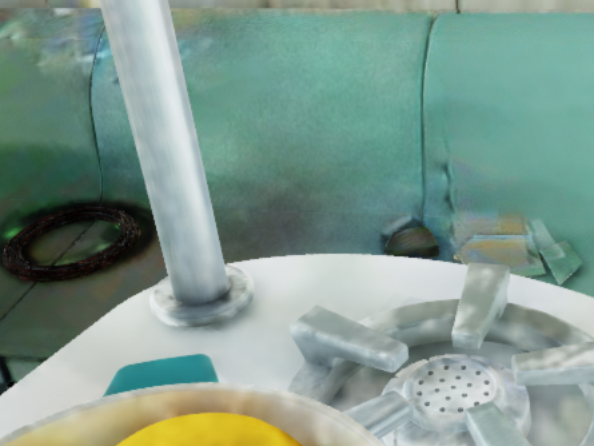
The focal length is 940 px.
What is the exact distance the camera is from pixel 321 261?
464 millimetres

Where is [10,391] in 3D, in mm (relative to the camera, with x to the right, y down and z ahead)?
(-115, 70, 404)

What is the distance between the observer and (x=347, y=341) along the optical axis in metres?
0.36

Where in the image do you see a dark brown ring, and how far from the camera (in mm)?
(35,271), 2076 mm

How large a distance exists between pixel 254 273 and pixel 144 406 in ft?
0.70

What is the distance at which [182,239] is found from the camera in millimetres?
419

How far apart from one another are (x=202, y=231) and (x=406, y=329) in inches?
3.91

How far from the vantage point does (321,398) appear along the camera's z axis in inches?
14.15

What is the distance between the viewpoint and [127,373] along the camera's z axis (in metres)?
0.27

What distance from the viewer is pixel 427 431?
329 mm

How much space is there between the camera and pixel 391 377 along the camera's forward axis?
37.7 centimetres

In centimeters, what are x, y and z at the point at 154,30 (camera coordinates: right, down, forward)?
(-5.3, -7.3, 37.8)

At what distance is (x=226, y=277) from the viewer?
17.35 inches
